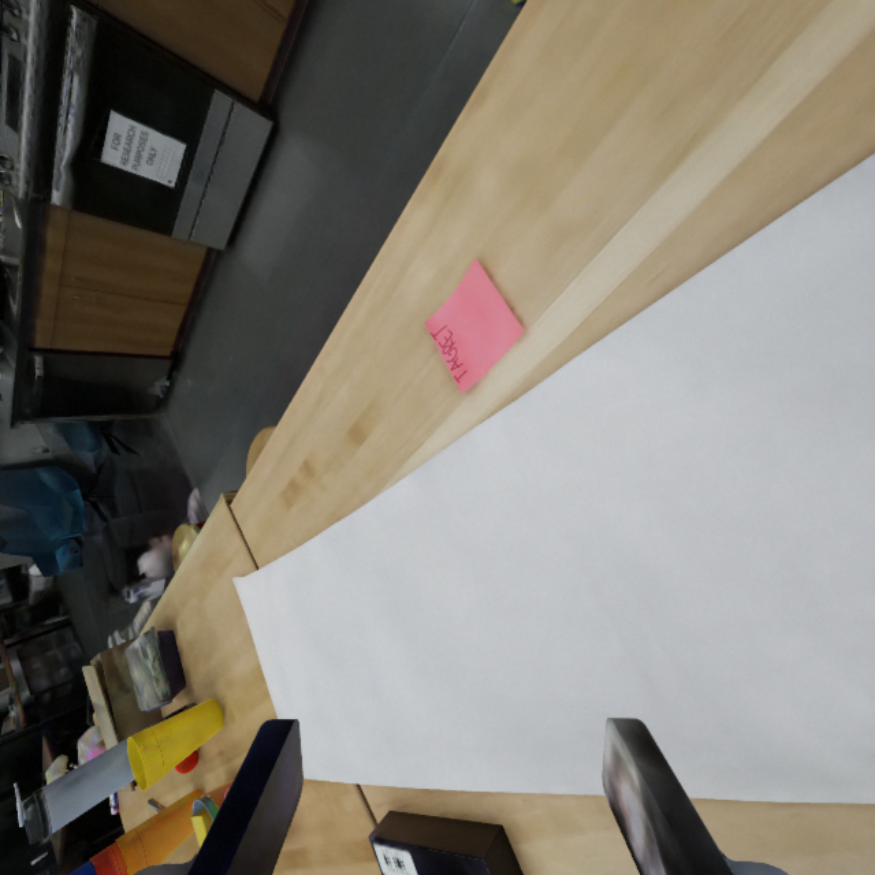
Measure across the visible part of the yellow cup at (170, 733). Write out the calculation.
True size ≈ 7.2 cm
Edges: (161, 722), (187, 755)
Size in the image = √((187 − 161)² + (755 − 722)²) = 42 px
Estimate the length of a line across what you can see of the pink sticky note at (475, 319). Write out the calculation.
True size ≈ 7.1 cm
Edges: (436, 347), (504, 301)
Size in the image = √((504 − 436)² + (347 − 301)²) = 82 px
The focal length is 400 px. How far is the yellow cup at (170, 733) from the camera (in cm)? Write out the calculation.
Distance from the camera = focal length × true size / size in the image = 400 × 7.2 / 42 = 68.6 cm
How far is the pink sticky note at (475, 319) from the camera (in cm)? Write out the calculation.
Distance from the camera = focal length × true size / size in the image = 400 × 7.1 / 82 = 34.6 cm
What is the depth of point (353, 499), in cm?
45.6
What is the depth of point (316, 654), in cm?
52.5
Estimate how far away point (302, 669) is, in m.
0.549
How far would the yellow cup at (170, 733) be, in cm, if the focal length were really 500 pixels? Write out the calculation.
Distance from the camera = focal length × true size / size in the image = 500 × 7.2 / 42 = 85.7 cm
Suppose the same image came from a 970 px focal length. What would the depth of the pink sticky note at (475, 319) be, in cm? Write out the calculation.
Distance from the camera = focal length × true size / size in the image = 970 × 7.1 / 82 = 84.0 cm
